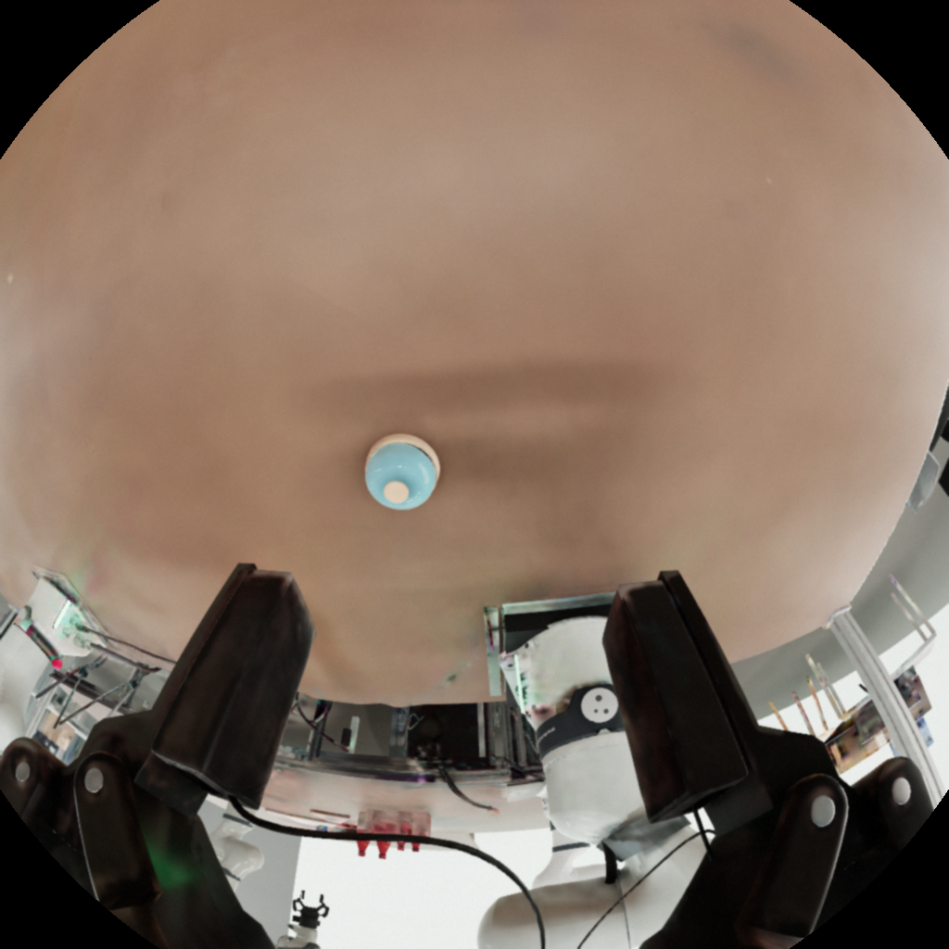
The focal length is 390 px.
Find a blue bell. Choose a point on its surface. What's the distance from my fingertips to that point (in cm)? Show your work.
Where the fingertips would meet: at (459, 576), depth ~ 9.1 cm
Blue bell: at (391, 459), depth ~ 30.6 cm
Forward = object depth - fingertip depth = 30.6 - 9.1 = 21.5 cm
Right of the fingertips ~ -6.2 cm
Down from the fingertips ~ -3.6 cm
Total distance = sqrt(forward**2 + right**2 + down**2) = sqrt(21.5**2 + (-6.2)**2 + (-3.6)**2) = 22.7 cm
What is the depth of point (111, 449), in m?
0.323
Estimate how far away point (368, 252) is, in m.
0.250
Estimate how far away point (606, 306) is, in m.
0.273
